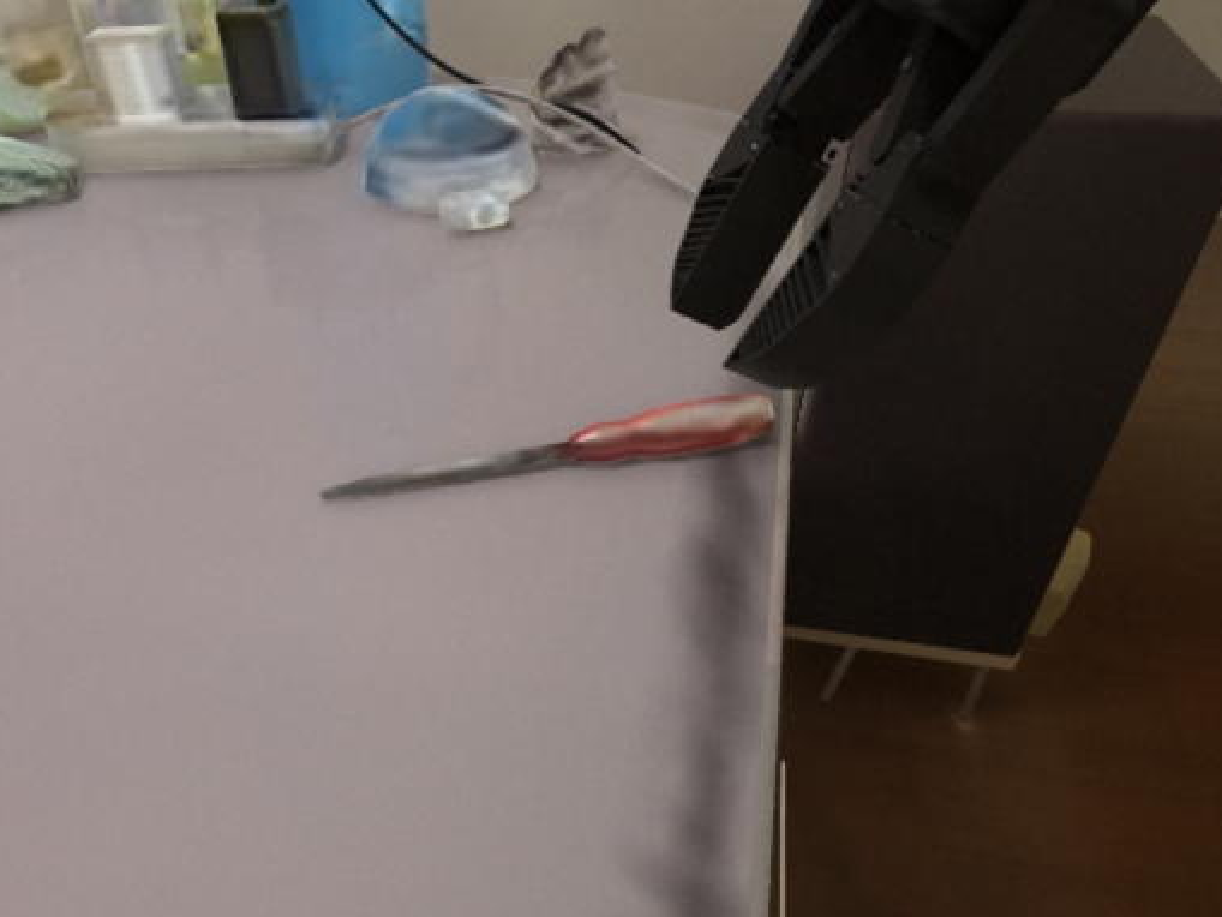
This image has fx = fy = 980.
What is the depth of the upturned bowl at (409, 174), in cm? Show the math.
Actual span ~ 9.9 cm
Edge pixels: (367, 150), (532, 150)
Span in pixels = 532 - 367 = 165 px
Depth = focal length * actual span / span in pixels = 980 * 9.9 / 165 = 58.8 cm
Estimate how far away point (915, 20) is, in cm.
27.7
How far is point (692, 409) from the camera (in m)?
0.37
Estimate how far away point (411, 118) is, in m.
0.57
